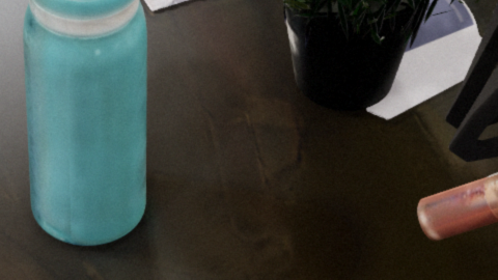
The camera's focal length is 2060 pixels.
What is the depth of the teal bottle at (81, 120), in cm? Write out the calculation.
True size: about 6.8 cm
Endpoints: (27, 122), (146, 119)
Apparent size = sqrt((146 - 27)^2 + (122 - 119)^2) = 119 px
Distance = focal length * true size / apparent size = 2060 * 6.8 / 119 = 117.7 cm
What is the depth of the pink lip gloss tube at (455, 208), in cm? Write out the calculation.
True size: about 2.4 cm
Endpoints: (449, 189), (463, 232)
Apparent size = sqrt((463 - 449)^2 + (232 - 189)^2) = 45 px
Distance = focal length * true size / apparent size = 2060 * 2.4 / 45 = 109.9 cm
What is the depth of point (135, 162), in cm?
119.8
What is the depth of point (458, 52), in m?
1.352
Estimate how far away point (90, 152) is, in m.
1.171
